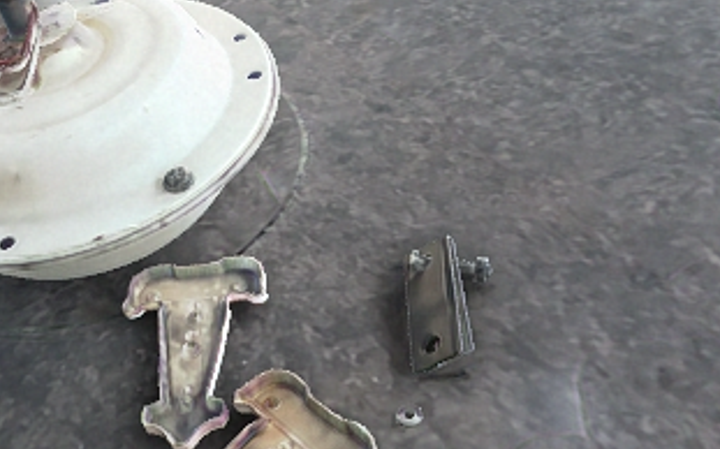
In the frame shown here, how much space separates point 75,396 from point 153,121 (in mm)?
113

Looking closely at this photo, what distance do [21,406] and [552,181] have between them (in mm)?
241

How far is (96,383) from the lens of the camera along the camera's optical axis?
1.165ft

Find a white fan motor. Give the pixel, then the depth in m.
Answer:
(109, 126), 0.353 m

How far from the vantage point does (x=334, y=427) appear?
0.324 m

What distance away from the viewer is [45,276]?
376 mm

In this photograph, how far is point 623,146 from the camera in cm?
42.5

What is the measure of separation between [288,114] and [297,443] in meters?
0.201

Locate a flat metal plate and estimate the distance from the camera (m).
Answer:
(429, 281), 0.367 m

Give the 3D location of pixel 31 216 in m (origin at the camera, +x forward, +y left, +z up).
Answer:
(0.351, 0.128, 0.003)

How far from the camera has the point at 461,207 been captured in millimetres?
408

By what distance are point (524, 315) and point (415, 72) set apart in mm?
170

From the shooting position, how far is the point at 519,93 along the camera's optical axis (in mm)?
461

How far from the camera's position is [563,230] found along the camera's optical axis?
0.391m

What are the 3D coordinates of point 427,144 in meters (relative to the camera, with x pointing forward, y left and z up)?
(0.441, -0.030, 0.036)

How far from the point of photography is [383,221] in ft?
1.333
